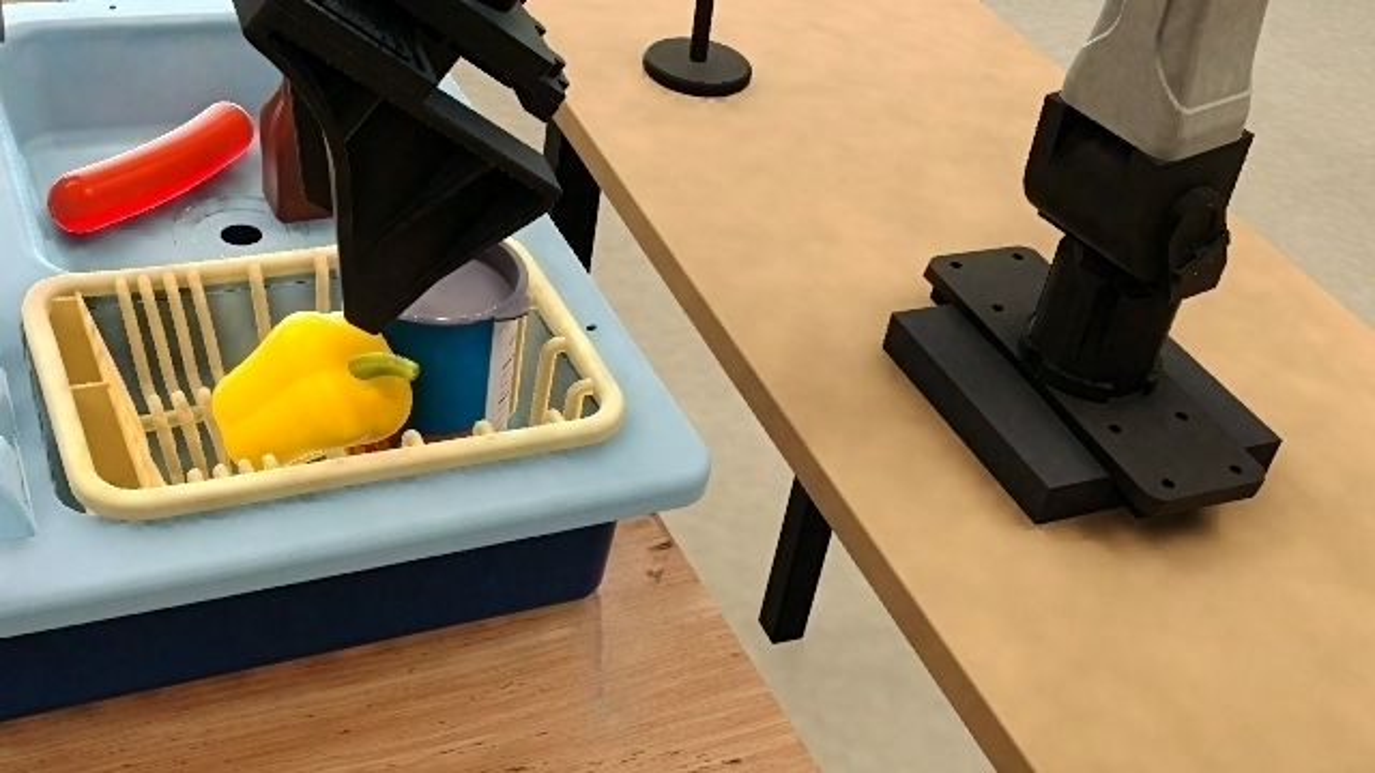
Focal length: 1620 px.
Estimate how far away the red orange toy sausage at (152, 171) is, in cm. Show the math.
Physical size ≈ 2.5 cm
Edges: (141, 146), (165, 199)
Size in the image = √((165 - 141)² + (199 - 146)²) = 58 px
Depth = focal length × physical size / size in the image = 1620 × 2.5 / 58 = 69.8 cm
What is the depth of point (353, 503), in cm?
51.4
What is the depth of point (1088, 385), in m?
0.760
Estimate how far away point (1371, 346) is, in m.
0.910
